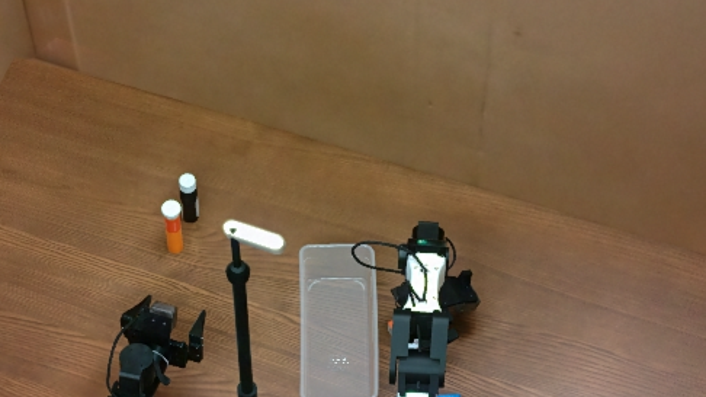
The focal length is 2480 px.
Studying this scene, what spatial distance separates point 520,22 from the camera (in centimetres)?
412.8

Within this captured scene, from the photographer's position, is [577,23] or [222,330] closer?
[577,23]

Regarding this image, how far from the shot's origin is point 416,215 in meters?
4.57

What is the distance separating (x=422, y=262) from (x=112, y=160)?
0.77m

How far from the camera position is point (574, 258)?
4.52 meters

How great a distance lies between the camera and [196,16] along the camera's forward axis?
4.45 meters

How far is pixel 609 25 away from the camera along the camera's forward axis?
13.292 ft

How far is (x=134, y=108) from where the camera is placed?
469.7cm

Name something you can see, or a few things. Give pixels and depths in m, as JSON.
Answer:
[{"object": "clear plastic container", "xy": [334, 297], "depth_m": 4.474}, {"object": "orange tube", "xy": [177, 245], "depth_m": 4.503}, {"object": "dark bottle", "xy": [189, 202], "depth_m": 4.504}]

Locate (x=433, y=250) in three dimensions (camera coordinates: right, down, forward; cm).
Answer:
(13.6, 8.8, 418.1)

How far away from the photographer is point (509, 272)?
450.7 cm

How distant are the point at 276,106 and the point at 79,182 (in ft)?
1.29

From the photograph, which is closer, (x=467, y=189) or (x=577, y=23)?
(x=577, y=23)

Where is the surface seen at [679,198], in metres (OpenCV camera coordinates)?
(0.579, 0.000, 4.406)

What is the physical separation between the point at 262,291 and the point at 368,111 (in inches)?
14.99

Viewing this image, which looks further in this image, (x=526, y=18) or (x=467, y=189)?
(x=467, y=189)

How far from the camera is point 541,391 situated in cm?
437.7

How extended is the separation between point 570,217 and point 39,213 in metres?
0.98
